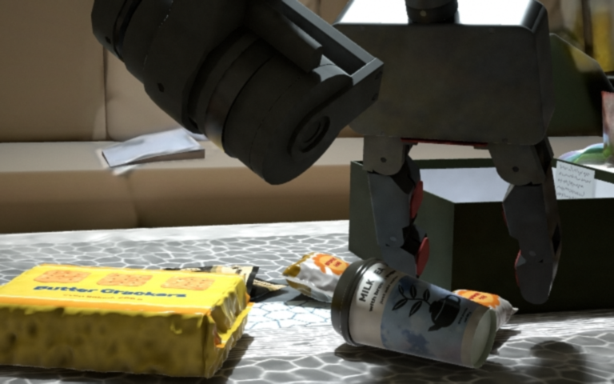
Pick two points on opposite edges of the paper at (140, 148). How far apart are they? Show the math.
Physical size: about 20.5 cm
Endpoints: (101, 152), (198, 143)
Apparent size = sqrt((198 - 101)^2 + (152 - 143)^2) = 97 px
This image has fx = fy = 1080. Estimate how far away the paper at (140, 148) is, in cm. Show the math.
Distance from the camera = focal length * physical size / apparent size = 1080 * 20.5 / 97 = 228.2 cm
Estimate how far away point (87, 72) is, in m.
2.520
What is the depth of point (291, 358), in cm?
96.4
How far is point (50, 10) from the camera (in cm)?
250.8
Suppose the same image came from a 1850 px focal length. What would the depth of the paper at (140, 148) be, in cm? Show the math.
Distance from the camera = focal length * physical size / apparent size = 1850 * 20.5 / 97 = 391.0 cm
